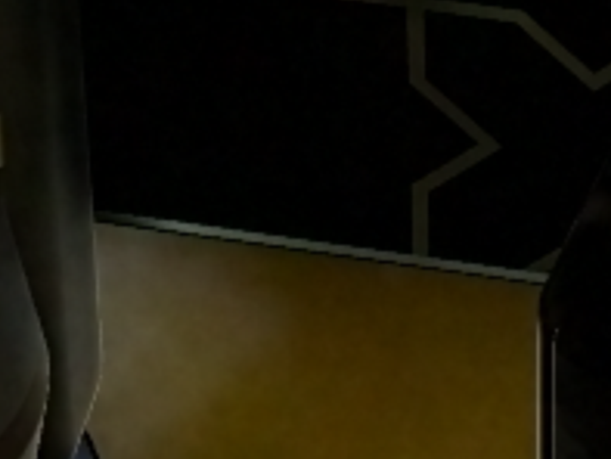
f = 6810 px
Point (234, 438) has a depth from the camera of 2.04 metres.
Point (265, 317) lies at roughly 2.08 metres from the camera.
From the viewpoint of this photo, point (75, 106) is 1.92 metres away.
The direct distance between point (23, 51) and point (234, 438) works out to 0.22 metres.
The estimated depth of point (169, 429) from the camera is 2.05 metres.
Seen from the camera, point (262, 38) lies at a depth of 2.04 metres.
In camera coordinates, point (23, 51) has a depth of 1.86 metres.
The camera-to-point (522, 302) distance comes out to 2.08 metres.
